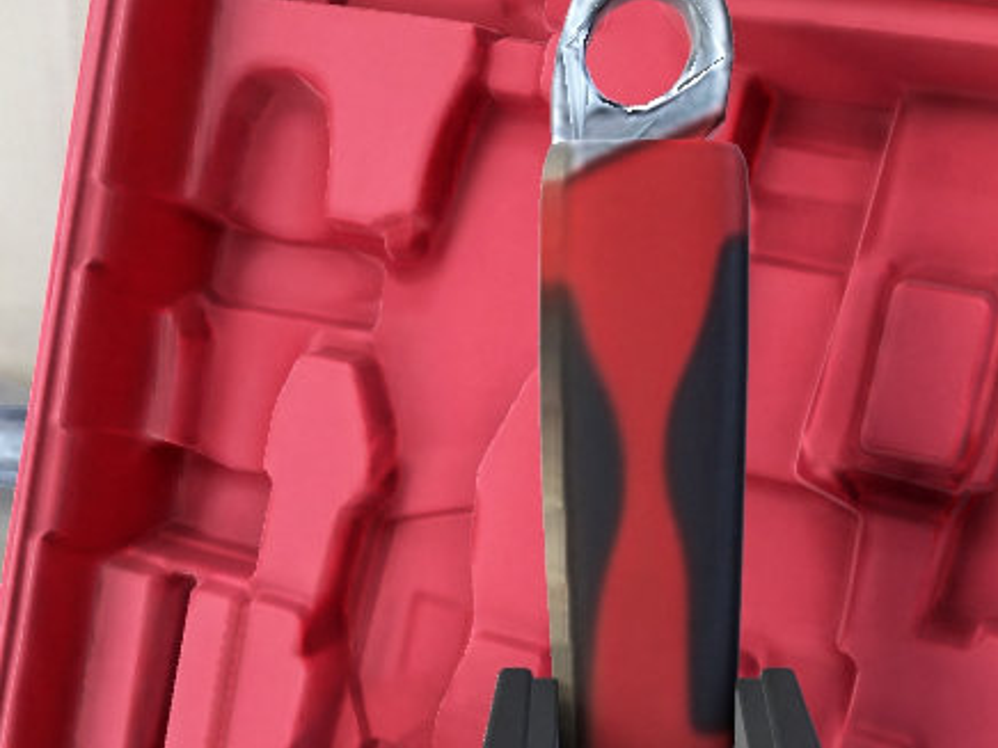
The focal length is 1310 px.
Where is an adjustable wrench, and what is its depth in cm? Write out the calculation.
Pixel: (651, 522)
Edge pixels: (540, 383), (747, 383)
Size in the image = 747 - 540 = 207 px
Actual size ~ 2.5 cm
Depth = focal length * actual size / size in the image = 1310 * 2.5 / 207 = 15.8 cm
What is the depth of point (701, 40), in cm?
15.5
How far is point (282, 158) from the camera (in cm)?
26.1
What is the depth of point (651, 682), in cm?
15.6
